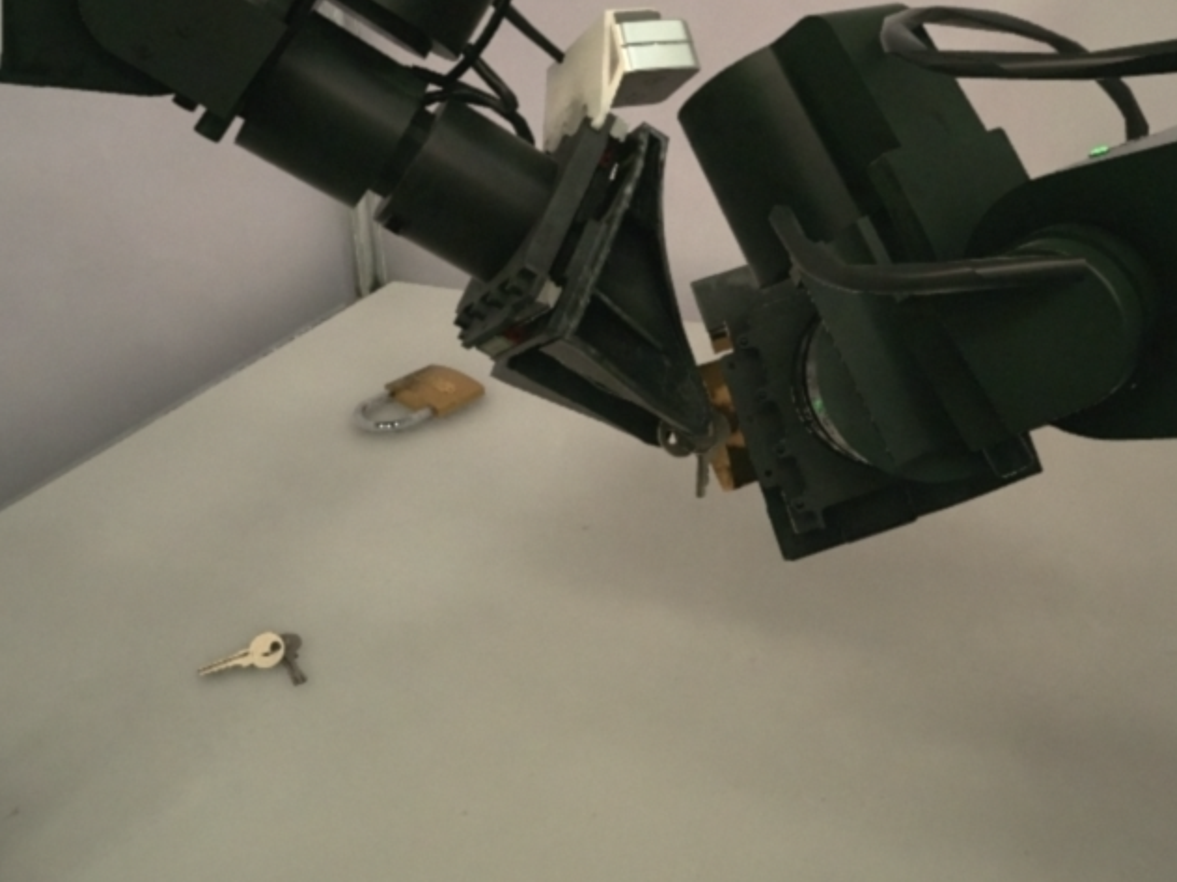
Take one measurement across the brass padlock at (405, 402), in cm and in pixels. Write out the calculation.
True size ≈ 10.0 cm
Endpoints: (356, 424), (467, 376)
Apparent size = √((467 - 356)² + (424 - 376)²) = 121 px
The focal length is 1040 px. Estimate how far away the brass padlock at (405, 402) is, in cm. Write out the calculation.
Depth = focal length × true size / apparent size = 1040 × 10.0 / 121 = 86.0 cm
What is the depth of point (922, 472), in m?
0.259
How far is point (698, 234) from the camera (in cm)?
103.2
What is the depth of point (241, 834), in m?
0.475
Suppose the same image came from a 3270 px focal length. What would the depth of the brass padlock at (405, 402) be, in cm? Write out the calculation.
Depth = focal length × true size / apparent size = 3270 × 10.0 / 121 = 270.2 cm
